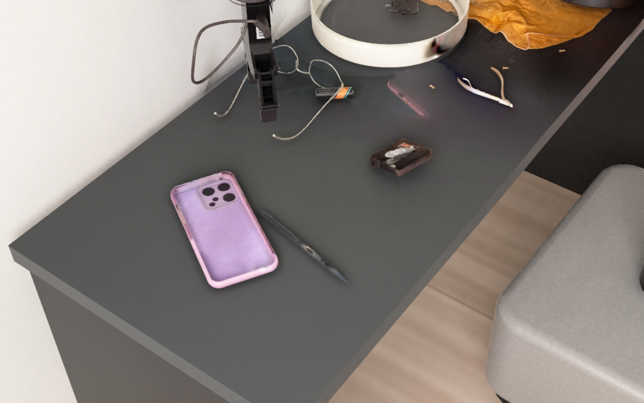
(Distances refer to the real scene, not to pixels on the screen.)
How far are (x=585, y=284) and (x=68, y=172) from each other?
86.9 cm

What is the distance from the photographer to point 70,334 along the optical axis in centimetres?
108.8

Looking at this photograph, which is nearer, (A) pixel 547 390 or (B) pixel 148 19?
(B) pixel 148 19

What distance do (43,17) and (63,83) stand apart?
8.5cm

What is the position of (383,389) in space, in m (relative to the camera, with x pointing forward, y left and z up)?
(1.693, -0.113, -0.346)

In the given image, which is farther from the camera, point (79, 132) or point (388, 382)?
point (388, 382)

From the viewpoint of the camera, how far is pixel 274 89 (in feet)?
3.35

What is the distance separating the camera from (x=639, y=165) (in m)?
1.90

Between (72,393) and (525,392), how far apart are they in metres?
0.74

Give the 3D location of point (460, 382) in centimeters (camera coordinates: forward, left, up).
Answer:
(170.1, -25.7, -33.5)

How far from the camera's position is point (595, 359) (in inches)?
55.39

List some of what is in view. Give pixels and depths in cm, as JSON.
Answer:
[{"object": "dark clock movement", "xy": [391, 155], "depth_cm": 107.0}, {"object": "wire rimmed eyeglasses", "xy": [320, 67], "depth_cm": 117.9}, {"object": "metal nippers", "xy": [497, 99], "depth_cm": 116.8}, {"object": "purple phone case", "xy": [235, 234], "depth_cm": 101.1}, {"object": "dark pointed rod", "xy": [330, 267], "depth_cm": 97.0}]

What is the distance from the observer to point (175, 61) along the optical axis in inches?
45.37

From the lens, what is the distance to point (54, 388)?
1212mm

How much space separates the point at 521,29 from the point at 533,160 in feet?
2.74

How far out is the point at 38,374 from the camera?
46.23 inches

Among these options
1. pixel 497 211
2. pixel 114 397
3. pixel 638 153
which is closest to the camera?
pixel 114 397

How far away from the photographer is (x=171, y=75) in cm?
115.7
